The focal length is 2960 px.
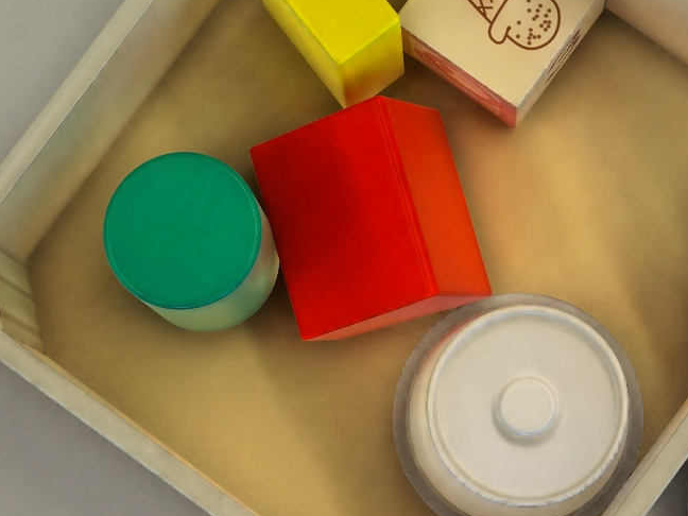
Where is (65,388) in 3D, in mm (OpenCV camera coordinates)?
(-50, 23, 533)

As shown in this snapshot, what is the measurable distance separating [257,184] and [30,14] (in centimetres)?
5.9

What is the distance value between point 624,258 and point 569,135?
27mm

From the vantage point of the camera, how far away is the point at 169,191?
1.754ft

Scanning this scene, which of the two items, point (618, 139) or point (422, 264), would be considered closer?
point (422, 264)

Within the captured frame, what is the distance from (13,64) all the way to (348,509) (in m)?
0.113

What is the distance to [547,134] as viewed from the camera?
0.593m

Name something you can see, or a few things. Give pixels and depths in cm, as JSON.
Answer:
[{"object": "green block", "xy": [186, 222], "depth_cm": 53.4}, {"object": "red block", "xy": [353, 187], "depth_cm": 56.0}]

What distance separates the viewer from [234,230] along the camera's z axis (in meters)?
0.533

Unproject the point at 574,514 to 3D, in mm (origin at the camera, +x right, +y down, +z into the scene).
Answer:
(45, 50, 581)

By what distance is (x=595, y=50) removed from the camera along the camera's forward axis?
59.5cm

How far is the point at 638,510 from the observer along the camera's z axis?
1.729ft

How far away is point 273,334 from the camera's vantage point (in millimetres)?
591

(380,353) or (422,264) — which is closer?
(422,264)

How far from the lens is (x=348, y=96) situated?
22.61 inches

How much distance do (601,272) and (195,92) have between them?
89mm

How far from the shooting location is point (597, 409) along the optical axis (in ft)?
1.782

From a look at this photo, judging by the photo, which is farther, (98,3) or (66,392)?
(98,3)
